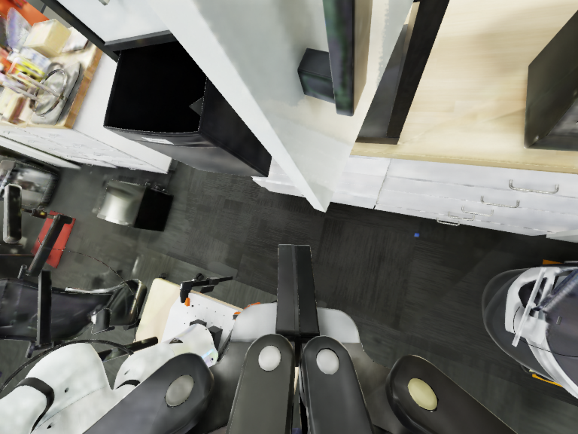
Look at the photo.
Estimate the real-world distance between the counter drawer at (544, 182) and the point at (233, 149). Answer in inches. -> 34.5 inches
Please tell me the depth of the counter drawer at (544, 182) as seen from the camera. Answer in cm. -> 57.5 centimetres
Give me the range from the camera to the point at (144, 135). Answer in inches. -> 18.4 inches
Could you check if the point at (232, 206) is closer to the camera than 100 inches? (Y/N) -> Y
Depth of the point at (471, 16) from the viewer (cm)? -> 62.4 centimetres
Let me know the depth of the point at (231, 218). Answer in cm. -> 176.8 centimetres
